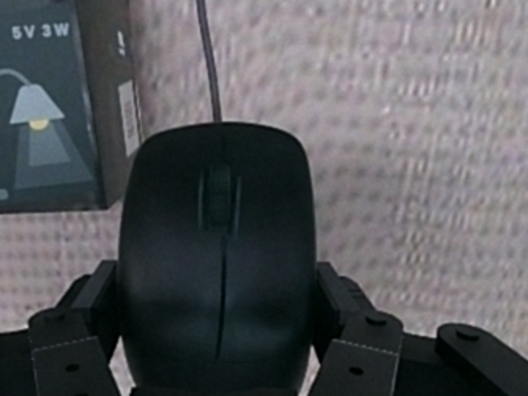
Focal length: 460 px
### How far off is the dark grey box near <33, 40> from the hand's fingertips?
The dark grey box near <33, 40> is 0.123 m away.

